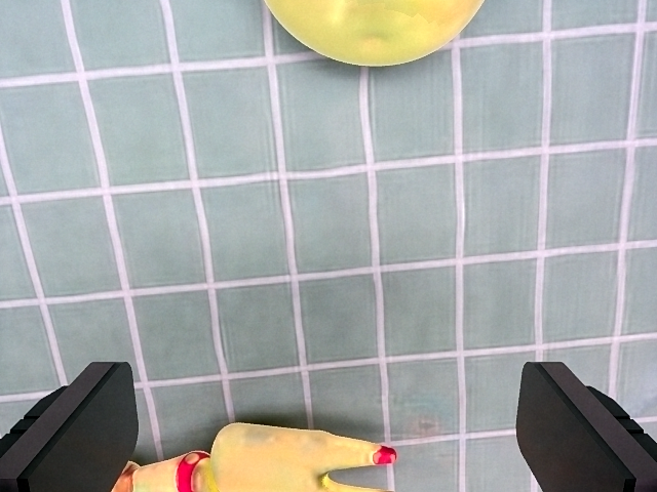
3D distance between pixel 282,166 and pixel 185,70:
5.5 cm
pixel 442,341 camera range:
23.6 cm
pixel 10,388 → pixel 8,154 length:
11.2 cm
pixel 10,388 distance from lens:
23.4 cm
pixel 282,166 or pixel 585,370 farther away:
pixel 585,370
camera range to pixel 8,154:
20.4 cm
